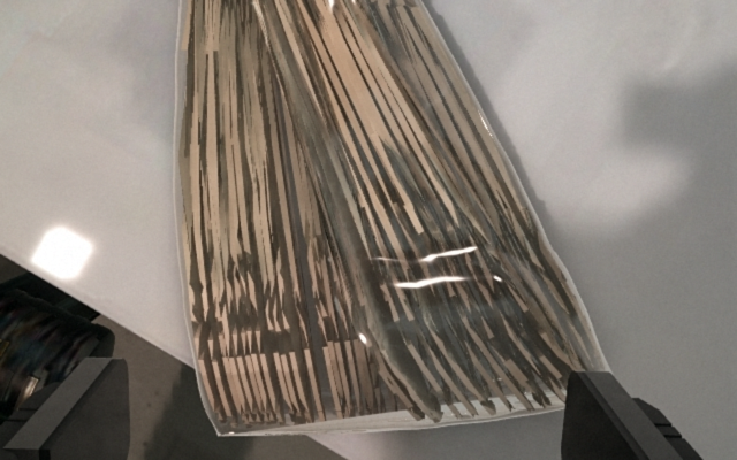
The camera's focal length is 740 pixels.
Prompt: If the gripper were to line up with the spot at x=485, y=92, would it shift left or right?
Response: right

Prompt: I want to know the distance between the gripper fingertips and the spot at x=127, y=92. I need it in cm. Just the number.
Response: 21.2

Prompt: How far does the TCP still need to travel forward to reach the level of the spot at x=485, y=92, in cm? Just the number.
Response: 18.4

Prompt: Please report the distance between the lens and the spot at x=137, y=307. I need it in cm. Just the number.
Response: 32.0

Prompt: how far is the spot at x=137, y=307 off the gripper centerline, left or right, in cm? Just the number. Use signs: + is left.
Response: 9.2

Prompt: image from the wrist: is it up or down to get on the spot at x=485, y=92
Response: up

